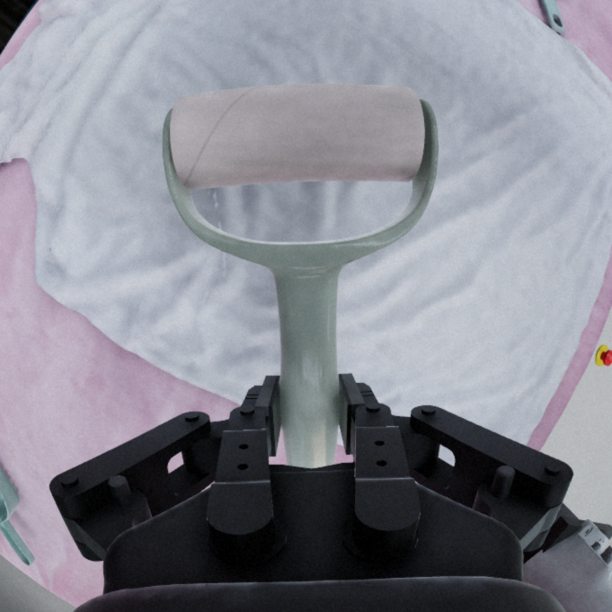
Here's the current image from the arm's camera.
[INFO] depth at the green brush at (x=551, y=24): 7 inches
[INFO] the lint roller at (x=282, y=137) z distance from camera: 4 inches
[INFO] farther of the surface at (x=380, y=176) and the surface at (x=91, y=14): the surface at (x=91, y=14)
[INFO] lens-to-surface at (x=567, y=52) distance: 7 inches
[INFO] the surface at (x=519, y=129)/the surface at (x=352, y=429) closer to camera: the surface at (x=352, y=429)
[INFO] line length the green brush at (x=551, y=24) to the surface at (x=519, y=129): 6 inches
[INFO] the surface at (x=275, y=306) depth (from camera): 8 inches
